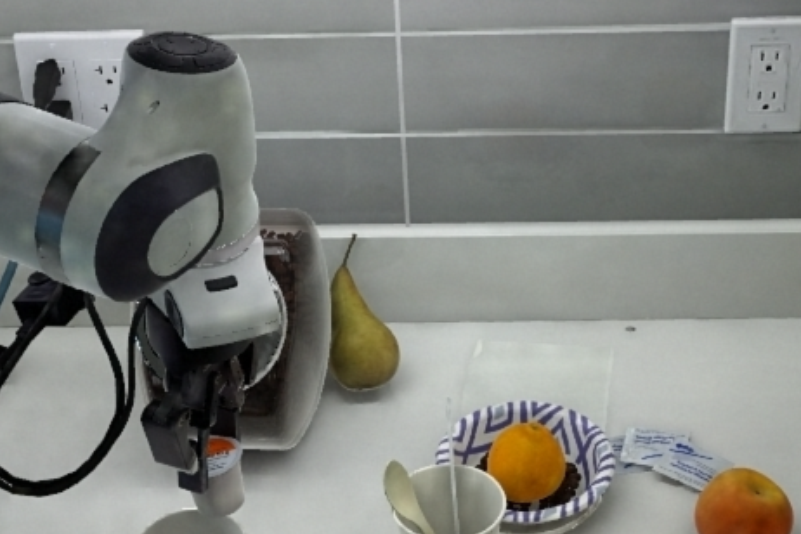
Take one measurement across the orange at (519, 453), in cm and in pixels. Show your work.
Real span ~ 6.6 cm
Endpoints: (502, 430), (549, 493)
Span in pixels = sqrt((549 - 502)**2 + (493 - 430)**2) = 79 px
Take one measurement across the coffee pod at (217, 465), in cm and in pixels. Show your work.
Real span ~ 6.1 cm
Endpoints: (217, 435), (217, 518)
Span in pixels = 518 - 435 = 83 px
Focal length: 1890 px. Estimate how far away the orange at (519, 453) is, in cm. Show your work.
Distance = focal length * real span / span in pixels = 1890 * 6.6 / 79 = 157.9 cm
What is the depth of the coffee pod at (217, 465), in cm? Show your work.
Distance = focal length * real span / span in pixels = 1890 * 6.1 / 83 = 138.9 cm
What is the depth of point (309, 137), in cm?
171.9
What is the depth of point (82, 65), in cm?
167.5
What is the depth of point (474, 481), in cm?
148.2
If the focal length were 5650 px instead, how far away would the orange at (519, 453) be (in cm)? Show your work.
Distance = focal length * real span / span in pixels = 5650 * 6.6 / 79 = 472.0 cm
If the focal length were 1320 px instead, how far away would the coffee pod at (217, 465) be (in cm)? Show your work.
Distance = focal length * real span / span in pixels = 1320 * 6.1 / 83 = 97.0 cm
